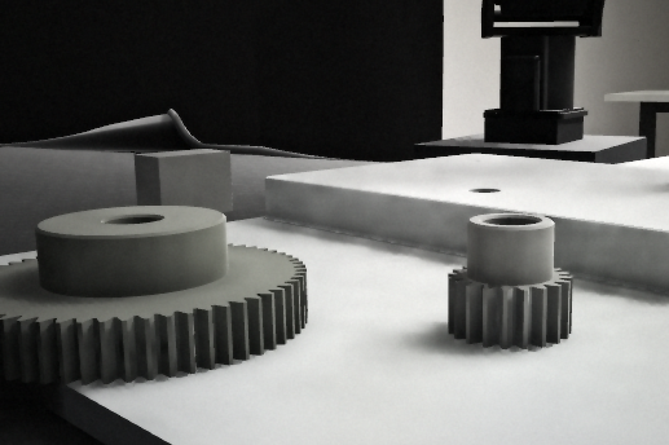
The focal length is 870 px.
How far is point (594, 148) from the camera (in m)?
0.618
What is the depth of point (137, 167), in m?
0.224
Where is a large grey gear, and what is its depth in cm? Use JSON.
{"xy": [216, 305], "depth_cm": 14.1}
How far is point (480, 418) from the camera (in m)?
0.120
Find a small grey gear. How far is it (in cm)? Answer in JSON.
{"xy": [515, 307], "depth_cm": 15.0}
